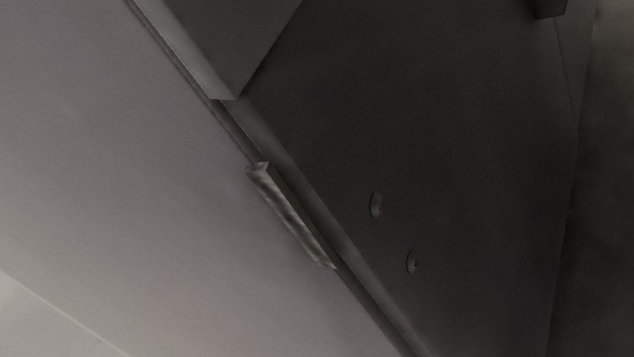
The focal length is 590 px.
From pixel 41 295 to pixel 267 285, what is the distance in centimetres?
25.3

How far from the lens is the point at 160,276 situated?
10.03 inches

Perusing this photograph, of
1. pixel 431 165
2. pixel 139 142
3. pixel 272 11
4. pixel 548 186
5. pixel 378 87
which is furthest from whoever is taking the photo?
pixel 548 186

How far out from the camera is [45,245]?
0.284 metres

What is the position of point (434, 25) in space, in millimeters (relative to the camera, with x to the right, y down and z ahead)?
(43, -56, 216)

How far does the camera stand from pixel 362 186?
0.567ft

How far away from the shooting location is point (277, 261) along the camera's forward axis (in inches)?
7.56

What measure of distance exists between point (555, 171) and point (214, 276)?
0.857 ft

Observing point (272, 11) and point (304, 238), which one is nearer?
point (272, 11)

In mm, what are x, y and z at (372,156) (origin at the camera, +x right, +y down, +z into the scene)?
(16, -7, 178)

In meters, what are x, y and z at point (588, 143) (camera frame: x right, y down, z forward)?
(0.234, -0.030, 0.518)

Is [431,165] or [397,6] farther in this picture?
[431,165]

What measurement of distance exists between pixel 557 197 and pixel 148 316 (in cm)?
27.2

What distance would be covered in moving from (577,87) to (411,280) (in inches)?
13.17

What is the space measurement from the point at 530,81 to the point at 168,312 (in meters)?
0.234

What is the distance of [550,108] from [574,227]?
138mm

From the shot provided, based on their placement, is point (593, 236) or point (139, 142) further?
point (593, 236)

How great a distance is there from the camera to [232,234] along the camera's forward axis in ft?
0.615

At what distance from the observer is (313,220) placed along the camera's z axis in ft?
0.555

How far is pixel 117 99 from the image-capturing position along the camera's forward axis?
0.471ft

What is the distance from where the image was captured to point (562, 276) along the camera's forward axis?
456mm

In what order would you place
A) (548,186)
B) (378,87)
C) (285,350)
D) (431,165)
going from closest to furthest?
(378,87) → (431,165) → (285,350) → (548,186)

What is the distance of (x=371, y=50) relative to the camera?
0.575 ft
